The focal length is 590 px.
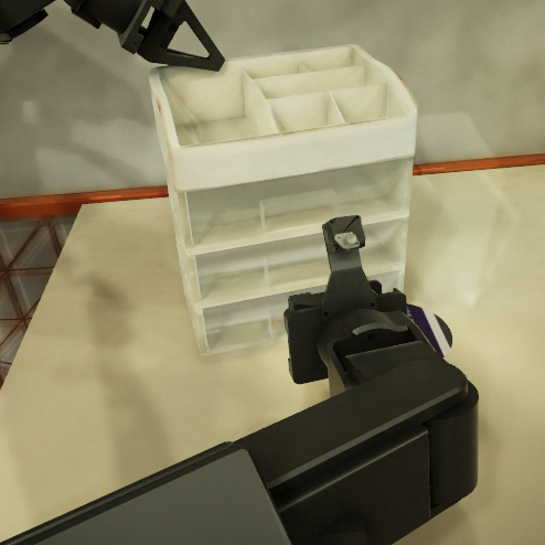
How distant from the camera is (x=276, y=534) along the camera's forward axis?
0.245 meters

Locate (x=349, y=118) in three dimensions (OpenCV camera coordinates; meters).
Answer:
(0.076, -0.153, 0.587)

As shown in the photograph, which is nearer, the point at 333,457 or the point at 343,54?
the point at 333,457

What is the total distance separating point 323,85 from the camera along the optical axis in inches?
24.34

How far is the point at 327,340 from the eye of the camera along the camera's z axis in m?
0.464

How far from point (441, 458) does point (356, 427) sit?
0.207ft

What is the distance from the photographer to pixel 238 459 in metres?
0.253

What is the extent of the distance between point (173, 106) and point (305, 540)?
18.88 inches

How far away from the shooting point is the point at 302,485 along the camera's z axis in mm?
285

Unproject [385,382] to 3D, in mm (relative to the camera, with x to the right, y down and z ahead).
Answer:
(66, 64, 349)

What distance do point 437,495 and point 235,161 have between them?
1.029ft

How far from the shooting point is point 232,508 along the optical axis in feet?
0.799

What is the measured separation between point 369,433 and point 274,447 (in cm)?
4.9

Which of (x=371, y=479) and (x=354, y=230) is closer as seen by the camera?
(x=371, y=479)

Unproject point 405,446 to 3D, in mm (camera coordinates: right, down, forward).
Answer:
(69, 90, 309)

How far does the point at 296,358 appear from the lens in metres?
0.484

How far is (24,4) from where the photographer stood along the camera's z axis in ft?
1.714

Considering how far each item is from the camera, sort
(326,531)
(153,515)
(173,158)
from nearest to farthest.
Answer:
(153,515) < (326,531) < (173,158)

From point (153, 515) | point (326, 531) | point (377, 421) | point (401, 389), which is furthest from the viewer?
point (401, 389)

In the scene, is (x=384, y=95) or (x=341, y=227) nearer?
(x=341, y=227)

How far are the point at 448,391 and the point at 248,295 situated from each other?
0.970 ft

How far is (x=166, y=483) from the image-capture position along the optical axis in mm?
239

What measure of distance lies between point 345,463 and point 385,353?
0.404 feet
